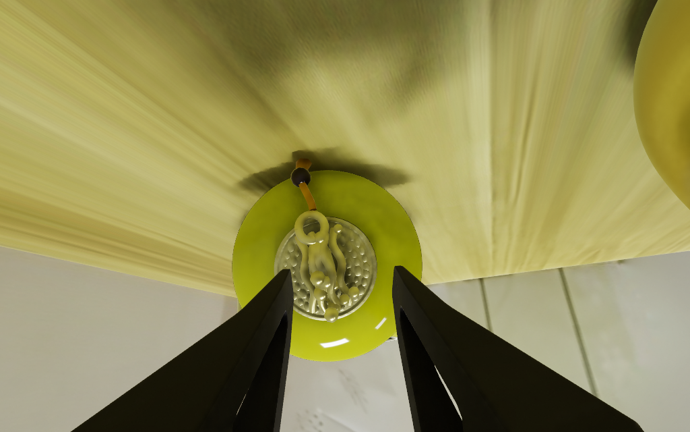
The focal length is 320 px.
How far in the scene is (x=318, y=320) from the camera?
154mm

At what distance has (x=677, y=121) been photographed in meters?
0.078

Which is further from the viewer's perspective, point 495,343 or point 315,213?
point 315,213

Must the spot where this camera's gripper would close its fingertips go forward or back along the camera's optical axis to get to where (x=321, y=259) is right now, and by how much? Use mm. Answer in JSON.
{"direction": "forward", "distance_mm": 22}

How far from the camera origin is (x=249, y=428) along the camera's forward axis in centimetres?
8.7

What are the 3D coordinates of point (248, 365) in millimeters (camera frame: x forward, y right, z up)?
(66, -20, -31)

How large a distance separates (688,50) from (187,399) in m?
0.123

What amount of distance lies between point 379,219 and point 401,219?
0.52 inches

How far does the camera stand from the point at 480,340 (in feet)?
0.215

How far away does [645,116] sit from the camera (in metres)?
0.090

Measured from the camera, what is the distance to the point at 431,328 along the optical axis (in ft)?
0.242

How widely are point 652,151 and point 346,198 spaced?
111 millimetres

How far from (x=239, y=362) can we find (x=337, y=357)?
0.370 feet

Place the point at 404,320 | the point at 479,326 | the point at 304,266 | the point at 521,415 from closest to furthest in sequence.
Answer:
the point at 521,415 < the point at 479,326 < the point at 404,320 < the point at 304,266

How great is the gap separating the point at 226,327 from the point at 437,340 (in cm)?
4.7

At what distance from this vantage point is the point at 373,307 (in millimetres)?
156

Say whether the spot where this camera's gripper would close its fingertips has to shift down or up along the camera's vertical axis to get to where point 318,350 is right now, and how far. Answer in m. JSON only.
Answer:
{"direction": "down", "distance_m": 0.043}

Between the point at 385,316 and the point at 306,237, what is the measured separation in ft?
0.185

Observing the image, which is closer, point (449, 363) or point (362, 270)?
point (449, 363)

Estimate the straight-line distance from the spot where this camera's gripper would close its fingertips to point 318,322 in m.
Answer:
0.047

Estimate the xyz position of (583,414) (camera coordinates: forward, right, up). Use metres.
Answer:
(0.046, 0.034, -0.028)

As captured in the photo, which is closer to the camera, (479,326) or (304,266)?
(479,326)

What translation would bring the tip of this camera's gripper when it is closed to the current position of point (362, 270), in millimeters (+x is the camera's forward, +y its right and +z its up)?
(33, 9, -2)

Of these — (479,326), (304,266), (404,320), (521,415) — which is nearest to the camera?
(521,415)

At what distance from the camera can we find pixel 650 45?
0.085m

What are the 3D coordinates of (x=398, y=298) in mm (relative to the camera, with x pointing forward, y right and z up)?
(107, 18, -27)

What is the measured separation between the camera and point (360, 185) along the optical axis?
16.6 centimetres
